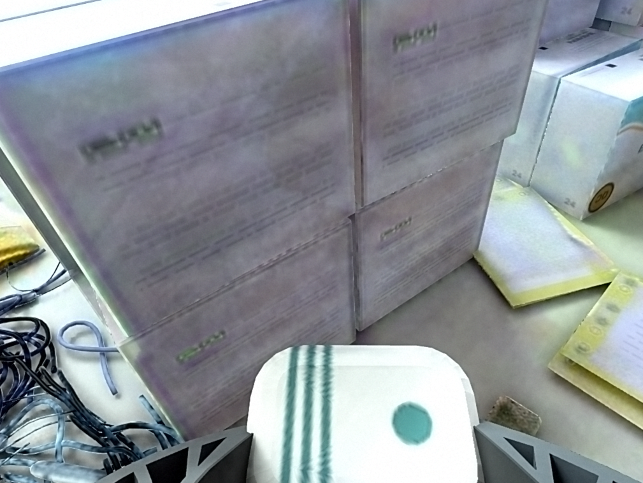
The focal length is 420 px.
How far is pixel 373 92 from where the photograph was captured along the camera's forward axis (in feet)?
0.503

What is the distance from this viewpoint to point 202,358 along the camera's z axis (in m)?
0.170

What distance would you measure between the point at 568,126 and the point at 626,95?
0.037 metres

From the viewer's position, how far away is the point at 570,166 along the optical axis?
0.288 m

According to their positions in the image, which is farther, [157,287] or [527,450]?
[157,287]

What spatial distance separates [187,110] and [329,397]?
0.279 ft

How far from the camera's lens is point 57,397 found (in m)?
0.217

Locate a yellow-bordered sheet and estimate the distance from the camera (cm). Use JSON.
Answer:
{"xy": [534, 238], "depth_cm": 28.2}

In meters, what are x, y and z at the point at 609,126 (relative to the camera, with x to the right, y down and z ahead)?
(0.175, -0.070, 0.255)

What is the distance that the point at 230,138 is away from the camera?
0.417 feet

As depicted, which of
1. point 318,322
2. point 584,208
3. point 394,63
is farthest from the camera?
point 584,208

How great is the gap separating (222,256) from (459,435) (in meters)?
0.093

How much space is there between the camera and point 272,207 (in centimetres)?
15.2

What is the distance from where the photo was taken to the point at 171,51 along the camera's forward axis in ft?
0.344

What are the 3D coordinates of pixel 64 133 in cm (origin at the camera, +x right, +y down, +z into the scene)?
(-6.1, -2.6, 10.0)

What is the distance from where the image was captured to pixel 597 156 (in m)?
0.269

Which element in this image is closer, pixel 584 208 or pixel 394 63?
pixel 394 63

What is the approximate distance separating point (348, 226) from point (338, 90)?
0.194 feet
